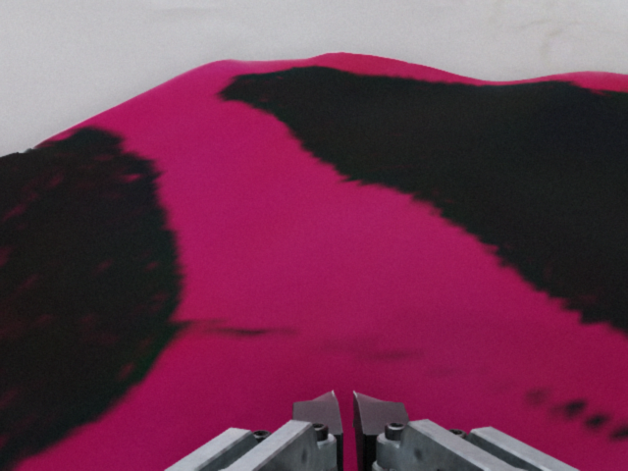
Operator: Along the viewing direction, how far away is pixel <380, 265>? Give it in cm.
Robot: 27.7 cm
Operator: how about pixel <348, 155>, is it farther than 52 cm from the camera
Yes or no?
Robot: no
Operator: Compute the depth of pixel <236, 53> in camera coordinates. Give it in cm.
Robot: 37.4 cm
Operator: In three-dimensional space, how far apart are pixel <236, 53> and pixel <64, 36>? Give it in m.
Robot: 0.091 m
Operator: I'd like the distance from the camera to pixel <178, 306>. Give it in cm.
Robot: 26.0 cm
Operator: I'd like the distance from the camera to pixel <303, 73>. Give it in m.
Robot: 0.345 m
